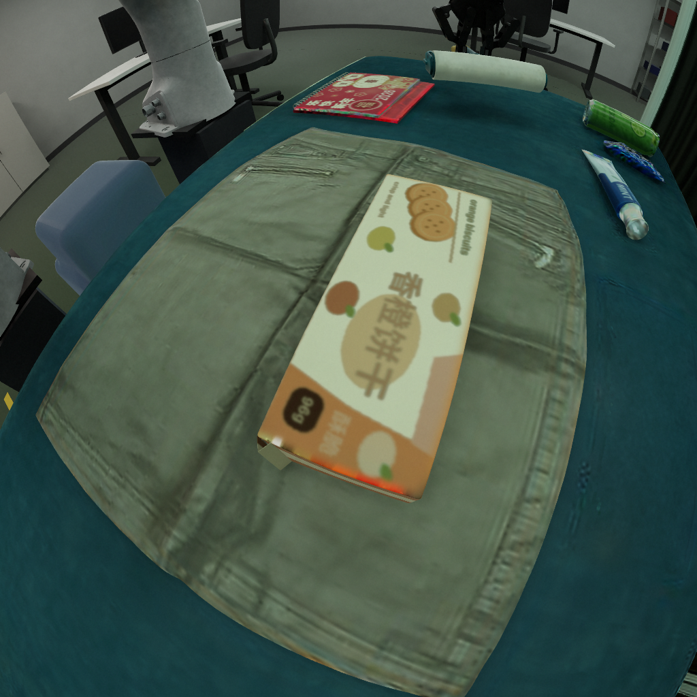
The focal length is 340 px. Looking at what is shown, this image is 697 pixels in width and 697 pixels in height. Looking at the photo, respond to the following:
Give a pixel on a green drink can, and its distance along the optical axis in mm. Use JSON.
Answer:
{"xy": [616, 121], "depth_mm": 365}

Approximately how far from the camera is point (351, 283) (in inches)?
7.96

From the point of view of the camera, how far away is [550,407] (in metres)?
0.206

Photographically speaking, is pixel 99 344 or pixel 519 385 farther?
pixel 99 344

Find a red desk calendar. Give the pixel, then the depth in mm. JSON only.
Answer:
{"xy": [367, 96], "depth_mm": 444}

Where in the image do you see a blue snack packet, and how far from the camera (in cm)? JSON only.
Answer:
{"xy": [640, 165], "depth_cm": 34.2}

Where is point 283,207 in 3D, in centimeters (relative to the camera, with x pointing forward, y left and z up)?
(31.9, 6.6, 14.2)

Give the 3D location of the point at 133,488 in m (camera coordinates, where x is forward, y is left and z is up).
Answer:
(0.198, 0.157, -0.102)

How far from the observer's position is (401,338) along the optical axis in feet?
0.598

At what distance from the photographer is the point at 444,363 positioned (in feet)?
0.569

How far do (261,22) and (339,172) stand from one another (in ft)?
6.985

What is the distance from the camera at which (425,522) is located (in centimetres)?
18.1

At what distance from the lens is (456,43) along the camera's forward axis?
1.131 feet

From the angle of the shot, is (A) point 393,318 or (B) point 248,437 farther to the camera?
(B) point 248,437

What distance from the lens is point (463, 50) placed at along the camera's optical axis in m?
0.352

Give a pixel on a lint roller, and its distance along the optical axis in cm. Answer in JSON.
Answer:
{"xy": [465, 68], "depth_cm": 31.6}

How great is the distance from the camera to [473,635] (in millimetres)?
143

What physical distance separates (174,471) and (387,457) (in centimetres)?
15.2

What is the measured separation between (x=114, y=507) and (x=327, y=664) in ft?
0.604

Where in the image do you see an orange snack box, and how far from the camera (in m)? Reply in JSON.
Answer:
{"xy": [359, 425], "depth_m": 0.162}

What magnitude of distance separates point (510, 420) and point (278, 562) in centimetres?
17.3

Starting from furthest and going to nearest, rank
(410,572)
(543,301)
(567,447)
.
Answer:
(543,301)
(567,447)
(410,572)
